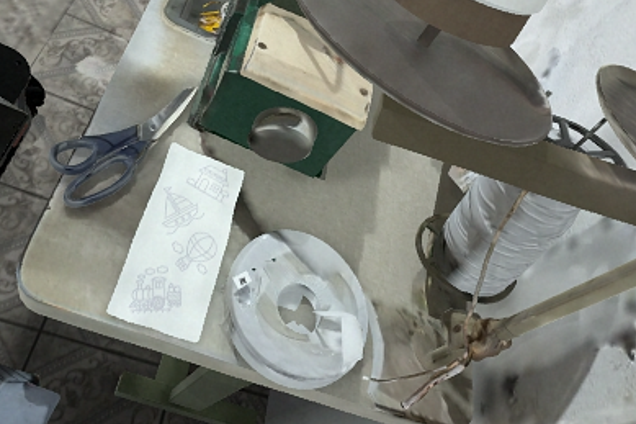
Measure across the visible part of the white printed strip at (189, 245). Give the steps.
True size ≈ 9.3 cm
Edges: (139, 227), (222, 258)
Size in the image = √((222 - 139)² + (258 - 227)²) = 89 px
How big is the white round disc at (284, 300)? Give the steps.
True size ≈ 16.2 cm
Edges: (238, 254), (352, 368)
Size in the image = √((352 - 238)² + (368 - 254)²) = 161 px
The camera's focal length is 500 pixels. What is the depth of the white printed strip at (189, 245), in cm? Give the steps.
Distance from the camera = focal length · true size / size in the image = 500 · 9.3 / 89 = 52.2 cm
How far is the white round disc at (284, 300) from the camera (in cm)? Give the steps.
Distance from the camera = focal length · true size / size in the image = 500 · 16.2 / 161 = 50.3 cm
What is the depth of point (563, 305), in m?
0.430
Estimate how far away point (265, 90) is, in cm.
52.3
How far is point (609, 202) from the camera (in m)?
0.283
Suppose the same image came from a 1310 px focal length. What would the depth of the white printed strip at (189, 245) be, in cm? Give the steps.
Distance from the camera = focal length · true size / size in the image = 1310 · 9.3 / 89 = 136.9 cm
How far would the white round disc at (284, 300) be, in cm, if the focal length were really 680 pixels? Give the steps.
Distance from the camera = focal length · true size / size in the image = 680 · 16.2 / 161 = 68.4 cm
